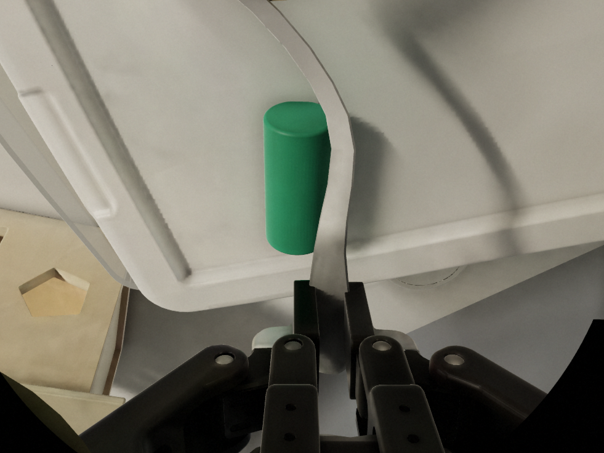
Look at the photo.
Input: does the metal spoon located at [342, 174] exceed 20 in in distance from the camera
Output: no
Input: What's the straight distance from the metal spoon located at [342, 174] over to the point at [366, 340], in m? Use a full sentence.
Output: The actual distance between the metal spoon located at [342, 174] and the point at [366, 340] is close to 0.054 m.
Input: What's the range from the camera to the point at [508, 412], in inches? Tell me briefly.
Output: The depth of the point at [508, 412] is 5.1 in.
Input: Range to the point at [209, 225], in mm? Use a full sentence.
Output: The distance from the camera to the point at [209, 225] is 268 mm.
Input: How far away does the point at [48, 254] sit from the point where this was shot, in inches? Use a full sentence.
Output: The point at [48, 254] appears at a camera distance of 15.0 in.
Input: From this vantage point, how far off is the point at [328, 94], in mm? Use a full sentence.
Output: From the lens, the point at [328, 94] is about 171 mm away.
